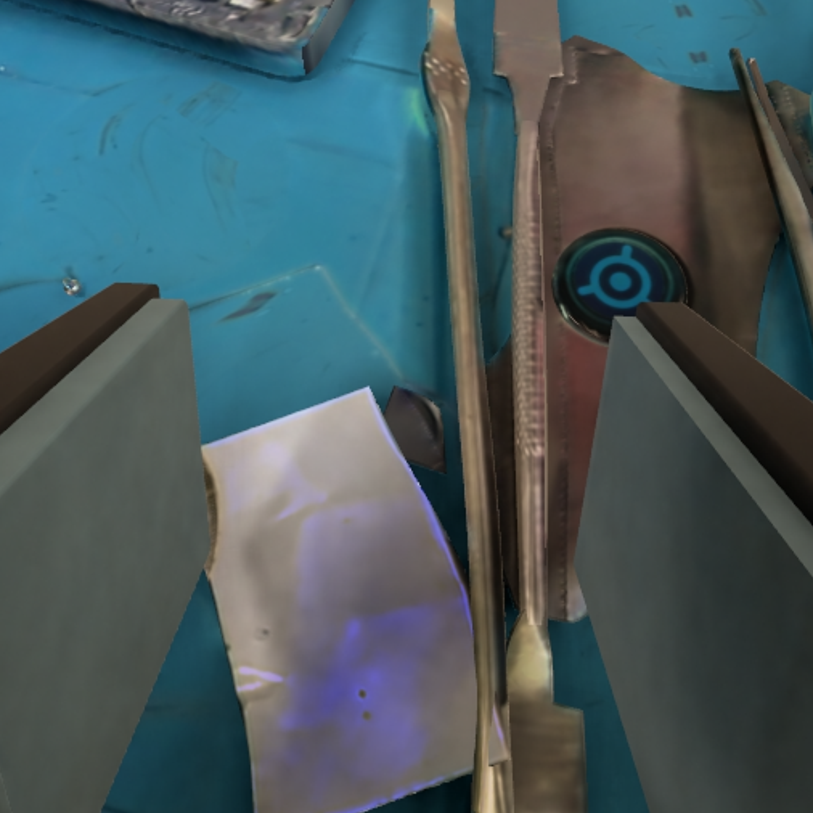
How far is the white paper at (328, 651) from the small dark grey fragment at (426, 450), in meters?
0.028 m
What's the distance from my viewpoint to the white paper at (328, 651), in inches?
3.3 in
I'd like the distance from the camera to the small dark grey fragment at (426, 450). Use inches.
3.8 in
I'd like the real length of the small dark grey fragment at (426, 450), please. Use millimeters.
14 mm
